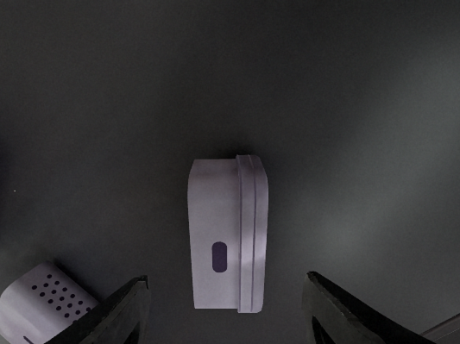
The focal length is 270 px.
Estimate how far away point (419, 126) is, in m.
0.112
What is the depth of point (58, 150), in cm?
19.0
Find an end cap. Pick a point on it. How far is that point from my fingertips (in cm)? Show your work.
Where the fingertips would meet: at (225, 289), depth: about 9.2 cm
End cap: at (215, 205), depth: about 10.5 cm
Forward = object depth - fingertip depth = 10.5 - 9.2 = 1.3 cm
Right of the fingertips: about -0.4 cm
Down from the fingertips: about -2.7 cm
Straight-line distance = sqrt(forward^2 + right^2 + down^2) = sqrt(1.3^2 + (-0.4)^2 + (-2.7)^2) = 3.0 cm
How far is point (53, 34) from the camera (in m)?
0.159
